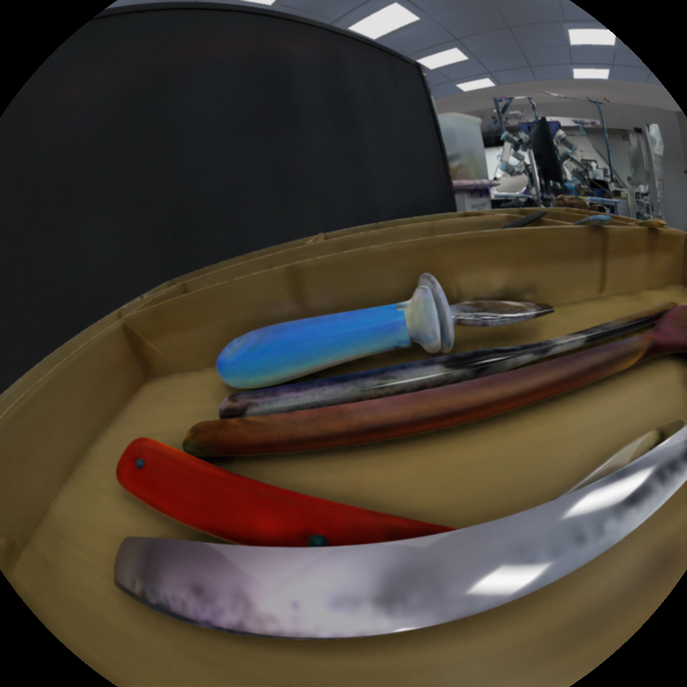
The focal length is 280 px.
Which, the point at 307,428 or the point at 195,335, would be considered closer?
the point at 307,428

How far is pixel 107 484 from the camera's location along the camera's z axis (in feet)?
0.211

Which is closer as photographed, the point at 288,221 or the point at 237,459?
the point at 237,459

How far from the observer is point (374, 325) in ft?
0.283

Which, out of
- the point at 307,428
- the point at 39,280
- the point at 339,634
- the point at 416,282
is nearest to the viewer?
the point at 339,634

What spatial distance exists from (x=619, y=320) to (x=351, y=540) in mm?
121

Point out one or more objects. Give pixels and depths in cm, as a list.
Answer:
- blue handled utensil (269, 355): 8.9 cm
- brown utensil (402, 409): 6.4 cm

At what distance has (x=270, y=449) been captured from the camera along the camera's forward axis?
2.53 inches

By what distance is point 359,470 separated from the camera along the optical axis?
61 mm

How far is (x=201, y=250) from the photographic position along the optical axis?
0.436m

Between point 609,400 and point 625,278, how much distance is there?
10.3 centimetres

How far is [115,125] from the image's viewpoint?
0.257 metres

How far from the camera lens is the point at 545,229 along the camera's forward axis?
0.092 meters

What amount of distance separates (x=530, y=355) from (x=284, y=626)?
89mm

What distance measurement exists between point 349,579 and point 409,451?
4.1 cm

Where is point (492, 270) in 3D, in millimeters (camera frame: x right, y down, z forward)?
(61, -30, 102)

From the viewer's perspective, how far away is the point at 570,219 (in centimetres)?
14.7

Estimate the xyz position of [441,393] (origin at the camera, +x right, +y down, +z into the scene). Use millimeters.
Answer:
(24, 12, 65)
